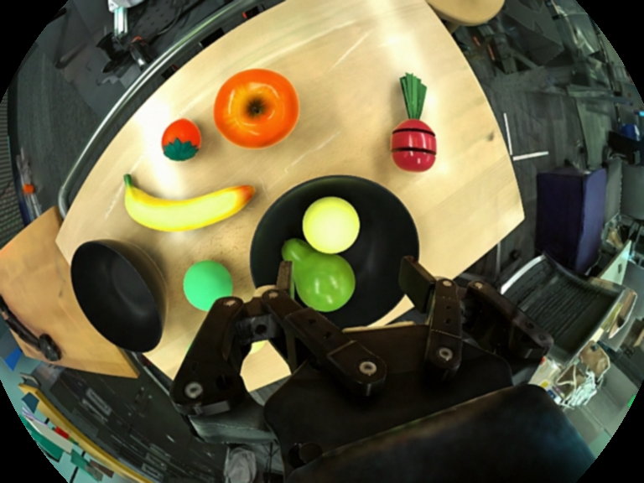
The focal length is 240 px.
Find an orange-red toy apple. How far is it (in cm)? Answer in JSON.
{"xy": [248, 125], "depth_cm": 16.7}
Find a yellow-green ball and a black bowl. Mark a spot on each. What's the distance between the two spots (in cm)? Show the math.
Yellow-green ball: pixel (324, 223), depth ≈ 22.2 cm
Black bowl: pixel (126, 280), depth ≈ 27.9 cm
Difference in the image plane ≈ 30.9 cm
Depth difference = 27.9 − 22.2 = 5.7 cm
Total distance = √(difference in the image plane² + depth difference²) = √(30.9² + 5.7²) = 31.4 cm
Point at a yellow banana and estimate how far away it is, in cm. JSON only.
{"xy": [187, 220], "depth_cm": 23.0}
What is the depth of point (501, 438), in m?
0.020
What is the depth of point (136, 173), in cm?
23.7
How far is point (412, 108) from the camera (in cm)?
22.6
